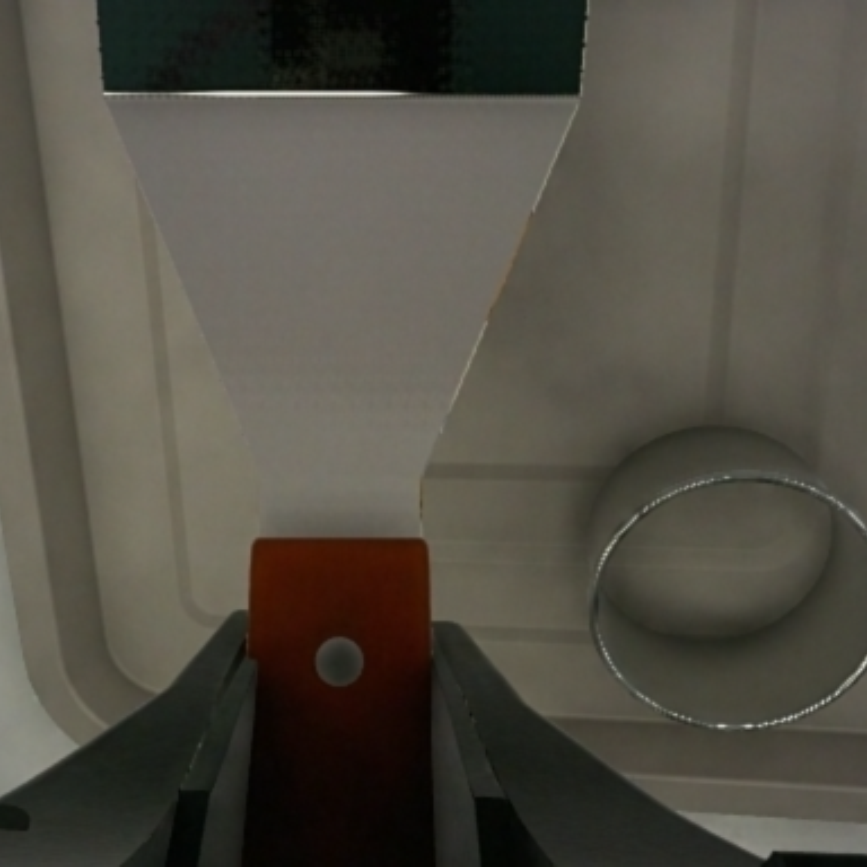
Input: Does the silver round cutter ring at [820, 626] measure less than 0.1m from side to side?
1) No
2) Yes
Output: 2) Yes
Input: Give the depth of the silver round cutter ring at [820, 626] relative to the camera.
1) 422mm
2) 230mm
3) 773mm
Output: 2) 230mm
